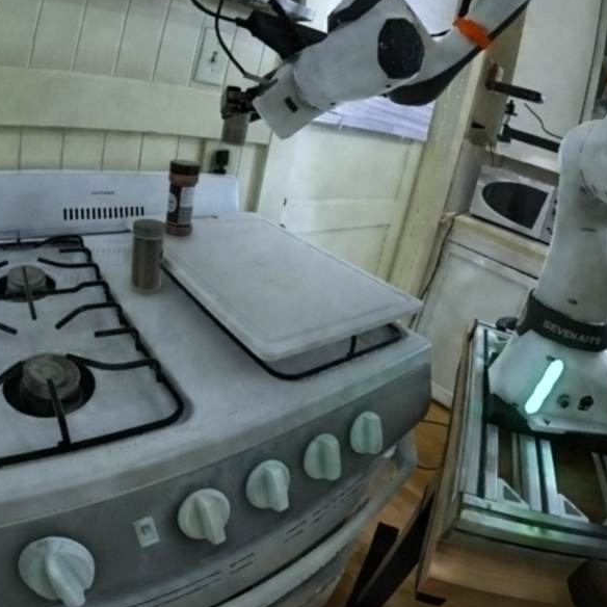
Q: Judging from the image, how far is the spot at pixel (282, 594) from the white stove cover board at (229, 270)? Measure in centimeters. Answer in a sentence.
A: Taking depth into account, the spot at pixel (282, 594) and the white stove cover board at (229, 270) are 55.4 cm apart.
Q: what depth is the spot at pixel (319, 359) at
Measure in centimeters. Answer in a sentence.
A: Relative to the camera, the spot at pixel (319, 359) sits at a depth of 52.1 cm.
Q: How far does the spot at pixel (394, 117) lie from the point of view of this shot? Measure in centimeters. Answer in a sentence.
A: From where the picture was taken, the spot at pixel (394, 117) is about 136.0 cm away.
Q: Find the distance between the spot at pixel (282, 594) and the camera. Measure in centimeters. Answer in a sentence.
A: From where the picture was taken, the spot at pixel (282, 594) is about 59.1 cm away.
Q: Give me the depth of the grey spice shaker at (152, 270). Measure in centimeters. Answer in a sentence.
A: From the look of it, the grey spice shaker at (152, 270) is 51.9 cm from the camera.
